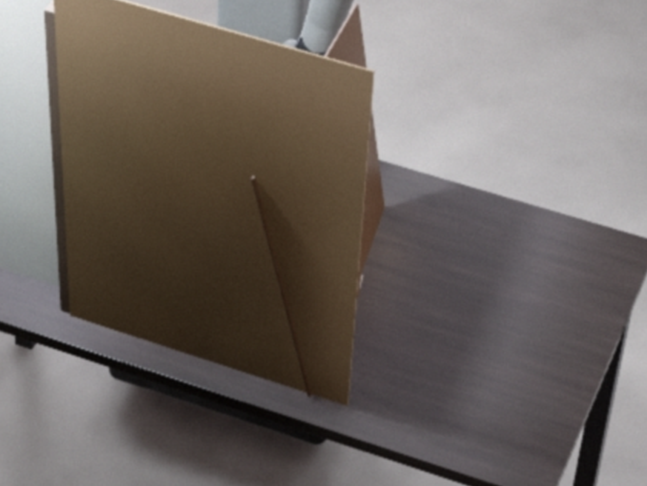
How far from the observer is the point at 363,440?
3.272 metres

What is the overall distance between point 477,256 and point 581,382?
0.336 metres

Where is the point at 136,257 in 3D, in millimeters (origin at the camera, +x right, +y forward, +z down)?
(-300, 3295, 23)

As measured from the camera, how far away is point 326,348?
10.688ft

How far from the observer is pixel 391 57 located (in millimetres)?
5251

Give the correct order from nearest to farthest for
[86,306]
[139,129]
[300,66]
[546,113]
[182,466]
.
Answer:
[300,66] → [139,129] → [86,306] → [182,466] → [546,113]

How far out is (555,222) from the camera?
12.071ft

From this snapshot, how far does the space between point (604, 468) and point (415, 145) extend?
1.084 meters

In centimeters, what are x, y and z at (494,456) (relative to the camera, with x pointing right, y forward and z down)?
(27.0, 326.0, 33.7)

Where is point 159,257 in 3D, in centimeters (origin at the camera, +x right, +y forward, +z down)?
(-26.2, 327.4, 2.3)

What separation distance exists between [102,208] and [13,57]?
0.274m

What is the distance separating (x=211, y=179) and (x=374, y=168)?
54.6 cm

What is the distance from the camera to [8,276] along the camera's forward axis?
3513mm

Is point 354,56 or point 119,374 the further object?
point 119,374

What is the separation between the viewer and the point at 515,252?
3.614 m

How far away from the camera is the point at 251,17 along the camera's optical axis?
3757 millimetres

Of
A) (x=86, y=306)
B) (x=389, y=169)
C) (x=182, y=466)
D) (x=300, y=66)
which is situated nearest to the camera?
(x=300, y=66)

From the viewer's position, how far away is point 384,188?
146.71 inches

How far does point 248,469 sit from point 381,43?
1.492m

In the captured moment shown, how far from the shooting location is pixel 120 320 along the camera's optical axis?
3.407 meters

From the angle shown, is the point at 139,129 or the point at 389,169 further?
the point at 389,169

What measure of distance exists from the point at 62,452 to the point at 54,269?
83.8 centimetres
